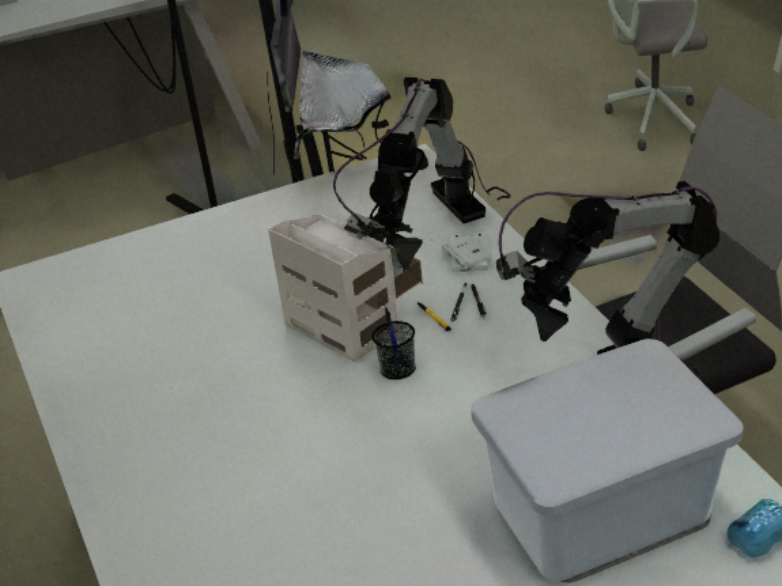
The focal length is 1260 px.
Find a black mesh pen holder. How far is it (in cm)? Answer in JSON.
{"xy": [391, 359], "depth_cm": 271.2}
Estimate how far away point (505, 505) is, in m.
2.350
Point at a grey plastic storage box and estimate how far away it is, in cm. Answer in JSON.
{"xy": [577, 480], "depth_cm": 212.6}
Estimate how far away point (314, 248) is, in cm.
279.0
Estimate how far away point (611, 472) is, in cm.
213.8
